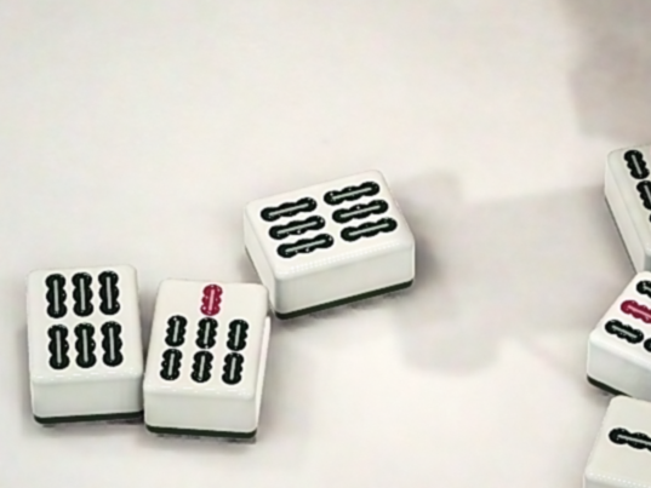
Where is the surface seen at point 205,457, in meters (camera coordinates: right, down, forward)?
(-0.035, 0.062, 1.390)

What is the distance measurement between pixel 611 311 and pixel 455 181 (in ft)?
0.29

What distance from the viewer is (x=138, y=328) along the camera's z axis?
139.4 centimetres

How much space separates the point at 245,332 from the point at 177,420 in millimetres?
33

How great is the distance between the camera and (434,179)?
146.4 cm

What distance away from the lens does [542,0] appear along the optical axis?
1516 mm

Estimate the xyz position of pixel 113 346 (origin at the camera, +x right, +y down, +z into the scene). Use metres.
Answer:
(-0.062, 0.030, 1.388)

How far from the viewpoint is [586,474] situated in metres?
1.36

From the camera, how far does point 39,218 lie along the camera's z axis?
145.4 cm

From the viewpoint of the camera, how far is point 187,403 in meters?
1.38

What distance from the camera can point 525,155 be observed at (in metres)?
1.47

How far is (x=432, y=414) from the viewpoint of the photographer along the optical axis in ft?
4.59

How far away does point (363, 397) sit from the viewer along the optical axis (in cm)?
140.5

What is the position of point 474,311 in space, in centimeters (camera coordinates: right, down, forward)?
(4.5, 2.0, 142.8)
